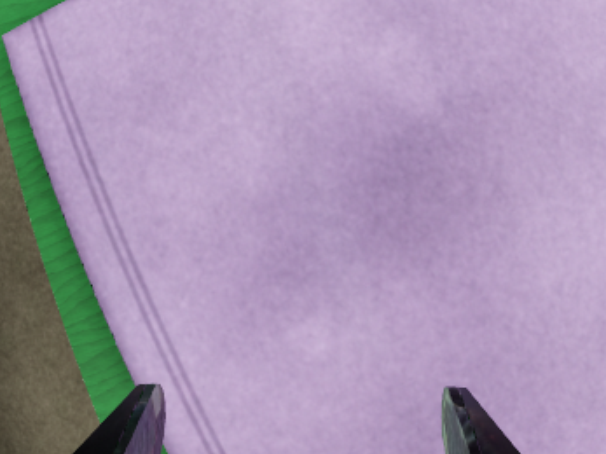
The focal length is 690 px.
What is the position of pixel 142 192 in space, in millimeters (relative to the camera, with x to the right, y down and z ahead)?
(-57, -11, 239)

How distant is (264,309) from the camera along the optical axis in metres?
0.23

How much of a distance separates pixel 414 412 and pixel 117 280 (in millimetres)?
112

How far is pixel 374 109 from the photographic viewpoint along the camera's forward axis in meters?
0.23

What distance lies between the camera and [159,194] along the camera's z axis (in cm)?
23.9

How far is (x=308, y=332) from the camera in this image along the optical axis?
0.758ft

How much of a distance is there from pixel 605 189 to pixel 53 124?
202mm

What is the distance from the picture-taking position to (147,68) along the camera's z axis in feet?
0.80

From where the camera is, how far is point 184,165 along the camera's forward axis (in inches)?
9.41

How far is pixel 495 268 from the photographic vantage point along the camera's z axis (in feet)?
0.75

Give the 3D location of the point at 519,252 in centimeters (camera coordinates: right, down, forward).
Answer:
(7.3, 1.0, 22.8)

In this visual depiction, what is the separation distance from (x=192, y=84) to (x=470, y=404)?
0.19 meters

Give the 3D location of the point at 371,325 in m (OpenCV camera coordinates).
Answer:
(0.023, 0.033, 0.230)

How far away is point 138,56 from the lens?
0.24 meters

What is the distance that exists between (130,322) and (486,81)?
0.495 ft

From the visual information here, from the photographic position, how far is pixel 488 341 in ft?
0.74

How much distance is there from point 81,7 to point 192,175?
81mm
